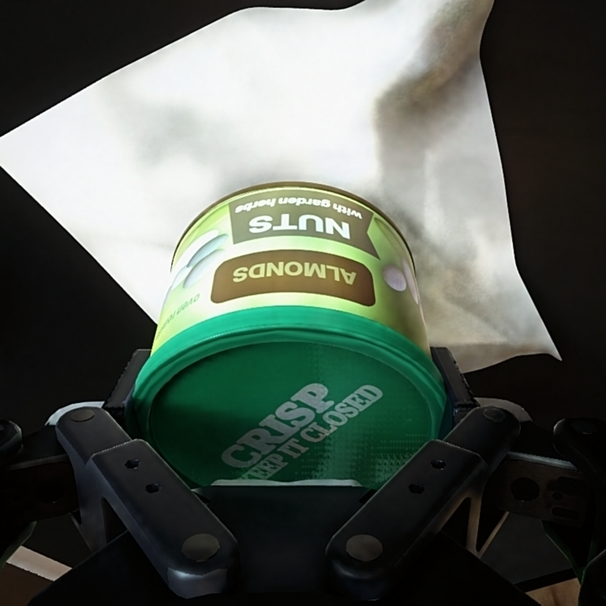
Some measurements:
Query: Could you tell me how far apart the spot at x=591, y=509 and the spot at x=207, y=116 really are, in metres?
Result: 0.146 metres
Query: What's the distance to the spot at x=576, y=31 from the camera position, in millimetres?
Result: 173 millimetres
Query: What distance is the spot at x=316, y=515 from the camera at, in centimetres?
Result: 11.5 centimetres
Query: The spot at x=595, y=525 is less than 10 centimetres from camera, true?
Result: no
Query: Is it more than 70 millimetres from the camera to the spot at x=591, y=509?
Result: yes
